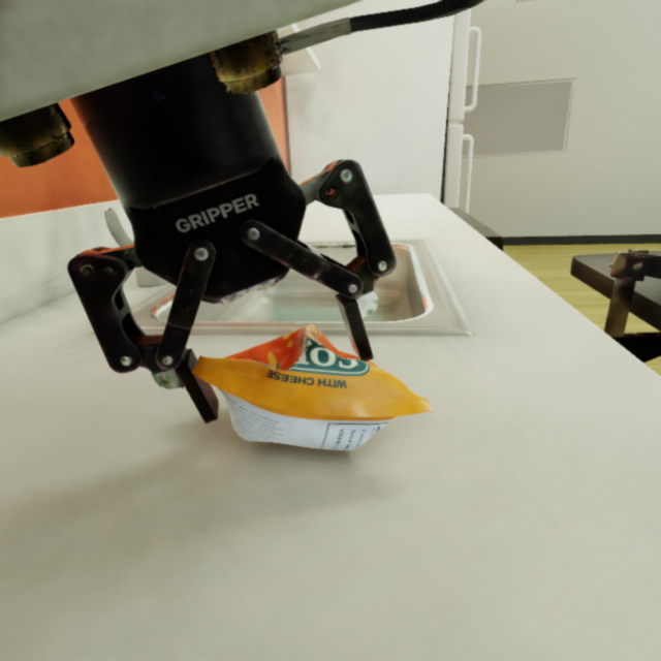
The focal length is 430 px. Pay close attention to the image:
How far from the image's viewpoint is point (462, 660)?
137 mm

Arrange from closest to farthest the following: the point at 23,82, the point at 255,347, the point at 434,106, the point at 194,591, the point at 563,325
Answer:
the point at 23,82 → the point at 194,591 → the point at 255,347 → the point at 563,325 → the point at 434,106

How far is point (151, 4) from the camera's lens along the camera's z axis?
0.308ft

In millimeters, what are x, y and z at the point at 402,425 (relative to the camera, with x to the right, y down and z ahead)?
(43, 57, 259)

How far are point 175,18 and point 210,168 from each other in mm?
71

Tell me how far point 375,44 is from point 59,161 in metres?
1.623

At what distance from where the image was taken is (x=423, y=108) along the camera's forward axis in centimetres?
183.4

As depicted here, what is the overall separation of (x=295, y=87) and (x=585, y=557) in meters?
2.053

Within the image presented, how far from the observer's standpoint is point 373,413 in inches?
8.18

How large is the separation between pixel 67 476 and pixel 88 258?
120mm

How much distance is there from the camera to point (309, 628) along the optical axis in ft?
0.487

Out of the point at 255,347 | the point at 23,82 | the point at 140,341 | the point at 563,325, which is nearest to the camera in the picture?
the point at 23,82

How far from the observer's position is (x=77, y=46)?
0.312 feet

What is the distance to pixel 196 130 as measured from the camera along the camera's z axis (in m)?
0.161

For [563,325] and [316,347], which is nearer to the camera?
[316,347]

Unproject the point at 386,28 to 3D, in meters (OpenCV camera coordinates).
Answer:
(0.227, -1.221, 1.744)

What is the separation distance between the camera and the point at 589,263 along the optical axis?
58.7 cm

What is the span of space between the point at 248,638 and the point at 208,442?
0.120 meters

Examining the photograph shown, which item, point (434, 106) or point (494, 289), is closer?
point (494, 289)

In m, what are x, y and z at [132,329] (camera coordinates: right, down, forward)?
(-0.104, 0.000, 0.227)

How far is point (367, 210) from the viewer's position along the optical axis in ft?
0.679

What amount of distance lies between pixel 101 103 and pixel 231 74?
0.070 metres

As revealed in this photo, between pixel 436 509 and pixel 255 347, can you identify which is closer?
pixel 436 509
